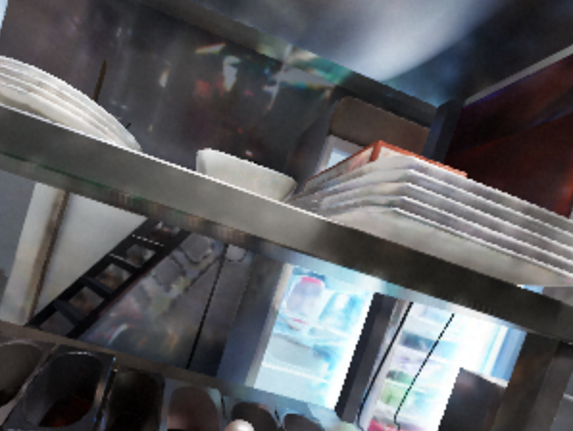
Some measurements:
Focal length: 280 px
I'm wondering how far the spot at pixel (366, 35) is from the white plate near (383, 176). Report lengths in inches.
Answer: 15.2 inches
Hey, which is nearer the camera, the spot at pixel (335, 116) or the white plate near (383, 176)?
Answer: the white plate near (383, 176)
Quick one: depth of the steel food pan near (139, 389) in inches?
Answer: 15.8 inches
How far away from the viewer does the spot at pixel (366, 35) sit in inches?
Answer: 23.4 inches
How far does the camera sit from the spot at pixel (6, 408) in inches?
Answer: 8.9 inches
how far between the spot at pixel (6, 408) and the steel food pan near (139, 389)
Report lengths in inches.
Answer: 8.1 inches
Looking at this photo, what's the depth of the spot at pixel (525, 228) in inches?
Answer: 13.4 inches
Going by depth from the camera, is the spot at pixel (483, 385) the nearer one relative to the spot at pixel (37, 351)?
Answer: no
